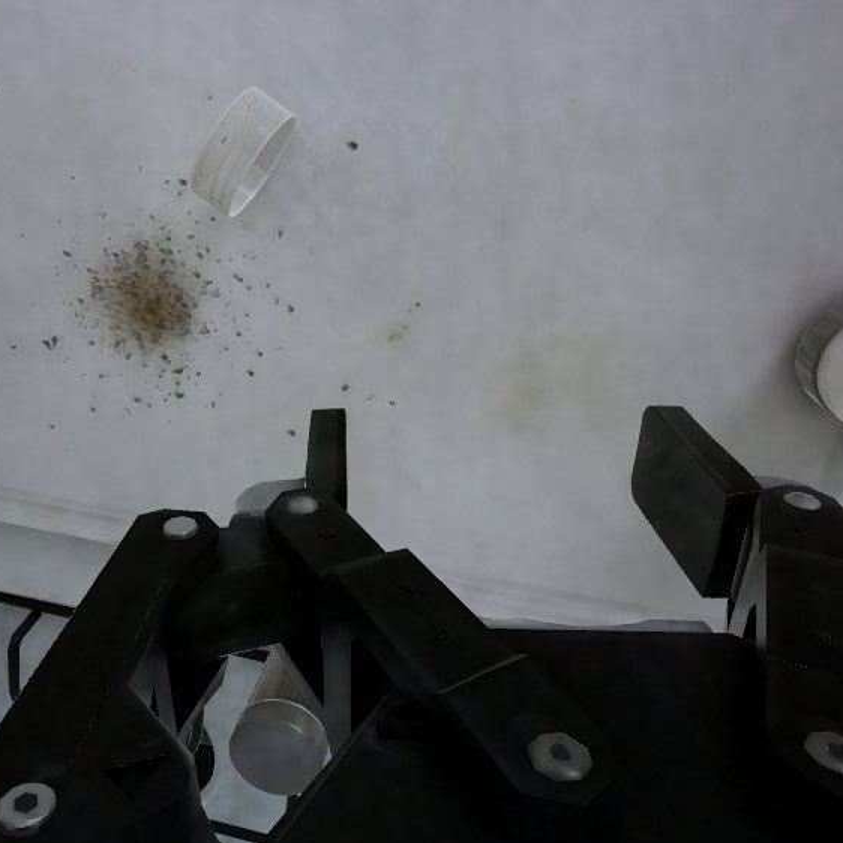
Operator: So is the burner grate at (x=14, y=689) closer to the fingertips, or the spot at (x=477, y=134)?
(A) the spot at (x=477, y=134)
(B) the burner grate at (x=14, y=689)
Robot: (A)
Operator: how far in front of the tool tip is the spot at (x=168, y=230), along the approach
(A) 18 cm
(B) 27 cm
Robot: (A)
Operator: Must the end effector translate rightward to align with the spot at (x=168, y=230)?
(A) No
(B) Yes
Robot: (A)
